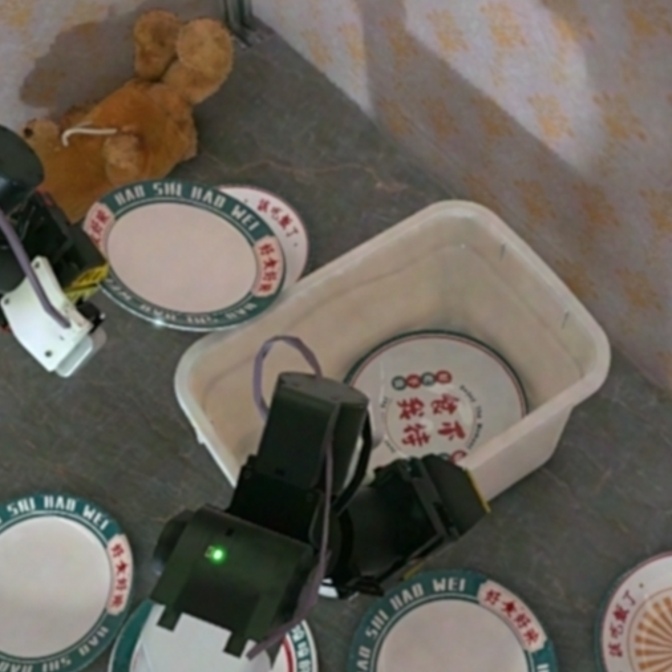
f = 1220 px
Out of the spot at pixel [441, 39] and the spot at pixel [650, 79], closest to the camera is the spot at pixel [650, 79].
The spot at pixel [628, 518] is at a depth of 1.150 m.
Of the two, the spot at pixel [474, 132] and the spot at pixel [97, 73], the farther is the spot at pixel [97, 73].
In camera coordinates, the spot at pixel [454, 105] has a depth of 1.243 m.
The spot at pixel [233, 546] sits 0.658 m from the camera.
